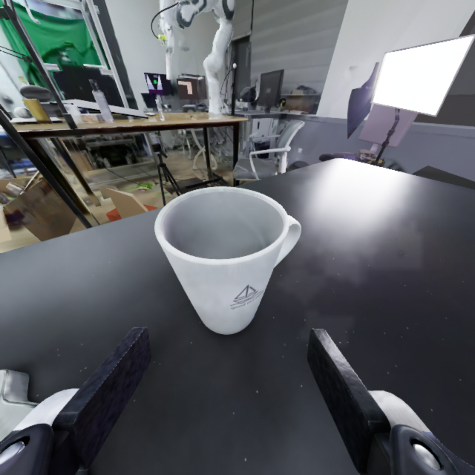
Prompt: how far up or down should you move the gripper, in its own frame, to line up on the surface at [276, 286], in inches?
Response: down by 1.2 inches

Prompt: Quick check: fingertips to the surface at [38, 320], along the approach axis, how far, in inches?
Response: 2.5 inches

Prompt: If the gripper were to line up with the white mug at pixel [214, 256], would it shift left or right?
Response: left

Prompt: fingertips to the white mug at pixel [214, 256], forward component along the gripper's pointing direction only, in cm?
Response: 8.6 centimetres

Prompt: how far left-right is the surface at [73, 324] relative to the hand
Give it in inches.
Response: left by 6.7 inches

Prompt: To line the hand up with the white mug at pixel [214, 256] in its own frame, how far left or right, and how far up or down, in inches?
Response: left by 0.9 inches / up by 0.6 inches

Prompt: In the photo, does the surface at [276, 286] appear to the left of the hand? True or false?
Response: false

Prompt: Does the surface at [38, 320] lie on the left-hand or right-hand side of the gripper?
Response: left

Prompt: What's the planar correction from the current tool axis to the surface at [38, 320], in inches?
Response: left by 8.3 inches / down by 1.9 inches

